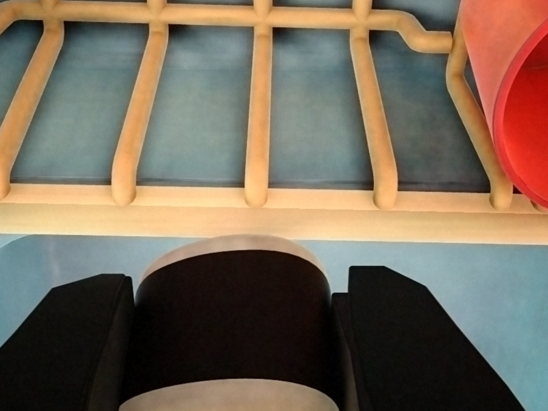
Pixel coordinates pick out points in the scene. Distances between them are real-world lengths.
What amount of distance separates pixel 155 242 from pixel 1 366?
0.14 metres

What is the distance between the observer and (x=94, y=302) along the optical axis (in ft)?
0.33

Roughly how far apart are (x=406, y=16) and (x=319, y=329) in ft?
0.32

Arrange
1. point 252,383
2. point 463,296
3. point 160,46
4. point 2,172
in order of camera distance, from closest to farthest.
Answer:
point 252,383 → point 2,172 → point 160,46 → point 463,296

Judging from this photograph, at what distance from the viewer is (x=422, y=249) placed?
0.731ft

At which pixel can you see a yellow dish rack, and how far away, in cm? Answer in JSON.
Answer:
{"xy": [312, 223], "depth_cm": 14.0}

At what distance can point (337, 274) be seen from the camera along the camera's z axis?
229mm

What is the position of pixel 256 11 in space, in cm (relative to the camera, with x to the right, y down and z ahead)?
(-0.4, -4.6, 17.2)

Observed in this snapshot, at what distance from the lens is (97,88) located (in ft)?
0.58

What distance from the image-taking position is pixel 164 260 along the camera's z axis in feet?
0.36

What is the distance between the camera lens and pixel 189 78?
7.14 inches

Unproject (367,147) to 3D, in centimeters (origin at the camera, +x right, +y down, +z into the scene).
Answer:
(2.0, -1.2, 15.7)

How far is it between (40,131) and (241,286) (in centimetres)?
8.2

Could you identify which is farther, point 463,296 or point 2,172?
point 463,296

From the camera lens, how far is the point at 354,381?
3.39 inches

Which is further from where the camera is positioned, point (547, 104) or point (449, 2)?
point (449, 2)

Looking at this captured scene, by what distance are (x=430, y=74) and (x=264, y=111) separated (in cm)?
5.4

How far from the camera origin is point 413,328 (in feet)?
0.31
